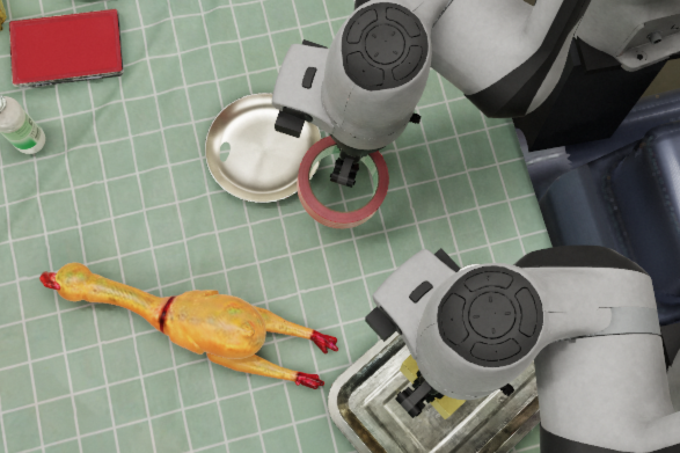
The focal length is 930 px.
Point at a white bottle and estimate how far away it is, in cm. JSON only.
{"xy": [15, 123], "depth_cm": 102.6}
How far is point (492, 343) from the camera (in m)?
0.619
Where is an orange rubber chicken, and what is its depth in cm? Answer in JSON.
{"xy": [233, 349], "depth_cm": 100.0}
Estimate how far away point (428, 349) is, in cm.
66.9
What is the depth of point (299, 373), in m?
1.045
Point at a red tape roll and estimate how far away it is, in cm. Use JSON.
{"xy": [335, 217], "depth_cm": 102.2}
